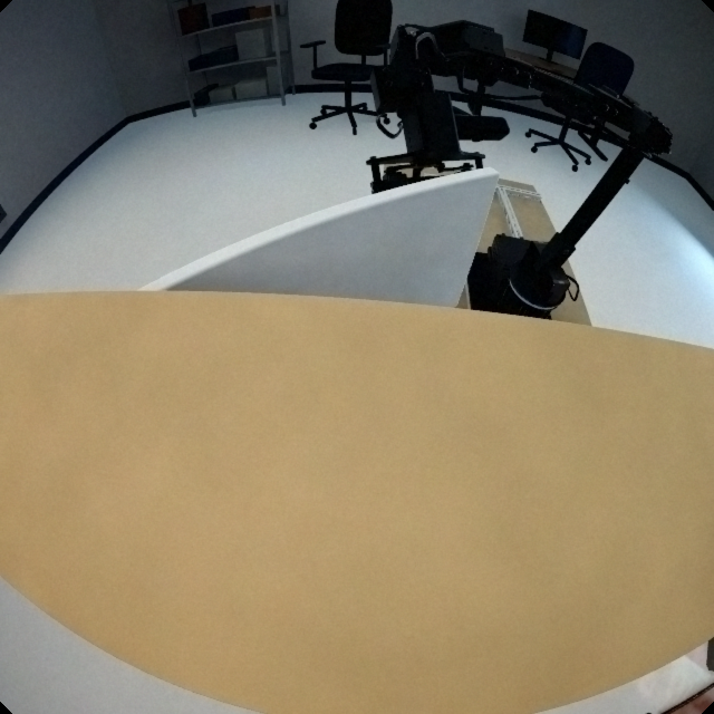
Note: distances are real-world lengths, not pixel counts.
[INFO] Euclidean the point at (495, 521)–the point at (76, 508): 0.11 m
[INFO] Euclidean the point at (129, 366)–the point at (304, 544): 0.07 m
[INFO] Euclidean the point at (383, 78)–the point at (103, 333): 0.25 m
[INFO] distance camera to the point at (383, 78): 0.19 m
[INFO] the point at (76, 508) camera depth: 0.07 m
